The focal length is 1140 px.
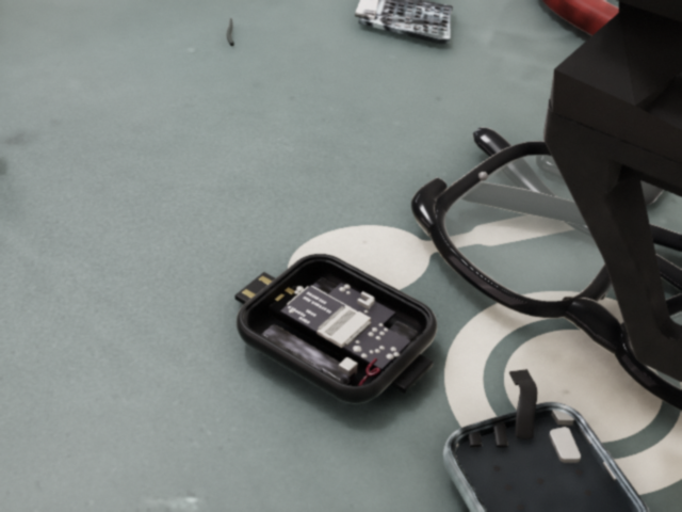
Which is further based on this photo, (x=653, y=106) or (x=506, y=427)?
(x=506, y=427)

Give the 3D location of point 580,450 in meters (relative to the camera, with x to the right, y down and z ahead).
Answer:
(0.059, 0.048, 0.279)

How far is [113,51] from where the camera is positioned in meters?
0.426

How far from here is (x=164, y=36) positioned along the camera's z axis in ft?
1.425

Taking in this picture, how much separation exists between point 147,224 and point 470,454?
0.131 meters

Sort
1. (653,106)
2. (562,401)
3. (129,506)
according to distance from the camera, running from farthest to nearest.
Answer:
1. (562,401)
2. (129,506)
3. (653,106)

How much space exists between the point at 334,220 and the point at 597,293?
0.086 metres

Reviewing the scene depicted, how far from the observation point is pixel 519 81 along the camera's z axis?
416mm

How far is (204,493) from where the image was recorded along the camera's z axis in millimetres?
276

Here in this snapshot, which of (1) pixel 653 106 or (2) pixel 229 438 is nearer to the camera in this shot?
(1) pixel 653 106

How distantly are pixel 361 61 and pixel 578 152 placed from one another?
0.202 m

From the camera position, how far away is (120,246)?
1.126 ft

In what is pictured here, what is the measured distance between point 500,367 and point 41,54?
218 mm

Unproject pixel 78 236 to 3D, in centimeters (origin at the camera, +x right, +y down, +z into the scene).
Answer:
(-8.0, -0.6, 34.7)

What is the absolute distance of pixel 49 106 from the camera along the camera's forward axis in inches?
15.68

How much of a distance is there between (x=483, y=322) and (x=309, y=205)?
0.235 feet

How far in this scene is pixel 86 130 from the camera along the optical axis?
1.272 ft

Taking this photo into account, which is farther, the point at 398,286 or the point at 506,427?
the point at 398,286

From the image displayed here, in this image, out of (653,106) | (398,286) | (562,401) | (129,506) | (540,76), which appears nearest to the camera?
(653,106)

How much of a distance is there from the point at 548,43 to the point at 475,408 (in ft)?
0.619

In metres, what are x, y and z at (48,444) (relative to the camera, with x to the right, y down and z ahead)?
(-0.073, 0.047, 0.287)

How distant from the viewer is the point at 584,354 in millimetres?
314

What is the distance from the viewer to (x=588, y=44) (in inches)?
9.02
